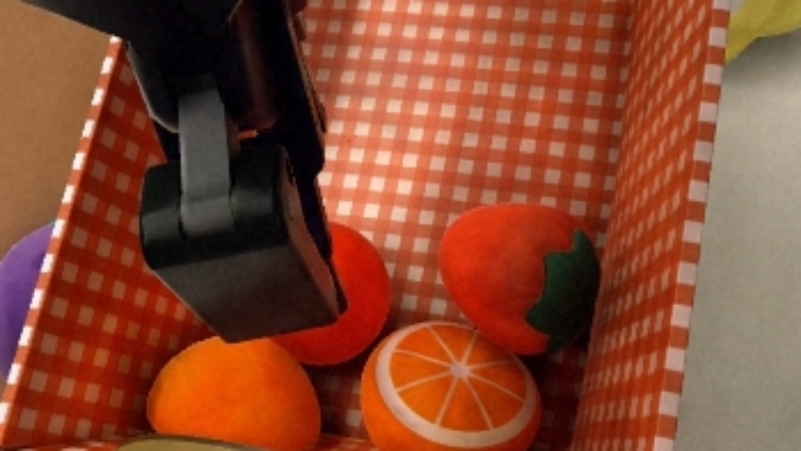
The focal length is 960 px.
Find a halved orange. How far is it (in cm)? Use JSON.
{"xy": [477, 385], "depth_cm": 29.2}
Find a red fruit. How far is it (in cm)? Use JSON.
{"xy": [506, 248], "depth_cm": 29.3}
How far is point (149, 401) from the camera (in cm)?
30.6
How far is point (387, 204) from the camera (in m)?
0.354
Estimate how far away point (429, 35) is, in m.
0.372
